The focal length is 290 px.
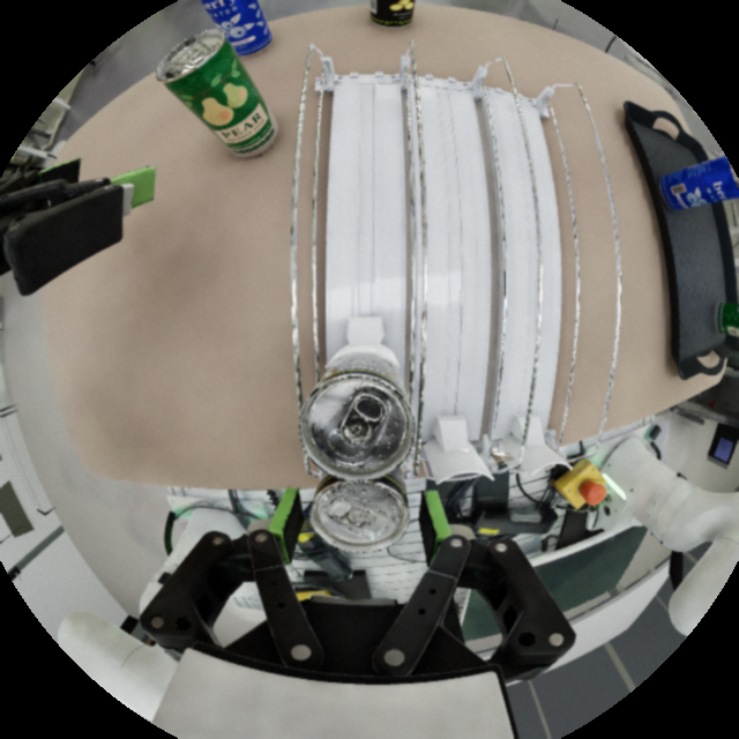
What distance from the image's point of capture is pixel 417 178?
200mm

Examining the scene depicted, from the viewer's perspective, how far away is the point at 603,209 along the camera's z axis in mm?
205

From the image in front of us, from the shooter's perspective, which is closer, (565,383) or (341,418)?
(341,418)

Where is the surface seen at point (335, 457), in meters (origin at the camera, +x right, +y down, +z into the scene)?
(-0.016, 0.042, 0.130)

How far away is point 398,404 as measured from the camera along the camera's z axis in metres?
0.124

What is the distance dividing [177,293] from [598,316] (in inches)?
17.02

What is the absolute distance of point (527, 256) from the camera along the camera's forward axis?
0.211m

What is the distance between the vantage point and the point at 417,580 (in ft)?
1.559

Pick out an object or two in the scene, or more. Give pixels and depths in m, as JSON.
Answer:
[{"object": "green can", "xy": [224, 90], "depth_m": 0.108}, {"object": "black soda can", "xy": [343, 521], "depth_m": 0.136}, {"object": "black serving tray", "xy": [687, 310], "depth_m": 0.217}]

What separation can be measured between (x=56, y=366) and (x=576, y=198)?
72.8 cm

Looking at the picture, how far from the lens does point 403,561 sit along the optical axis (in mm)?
463

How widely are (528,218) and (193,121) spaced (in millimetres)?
369

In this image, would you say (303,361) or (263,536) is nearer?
(263,536)

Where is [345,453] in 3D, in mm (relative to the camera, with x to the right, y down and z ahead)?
(-11, 39, 129)

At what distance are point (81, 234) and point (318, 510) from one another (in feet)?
0.576

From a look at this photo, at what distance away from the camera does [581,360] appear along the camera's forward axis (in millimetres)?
240

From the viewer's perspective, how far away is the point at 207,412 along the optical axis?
25.8 cm

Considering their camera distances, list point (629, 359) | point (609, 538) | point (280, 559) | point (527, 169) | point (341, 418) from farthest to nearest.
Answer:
point (609, 538) > point (629, 359) > point (527, 169) > point (341, 418) > point (280, 559)
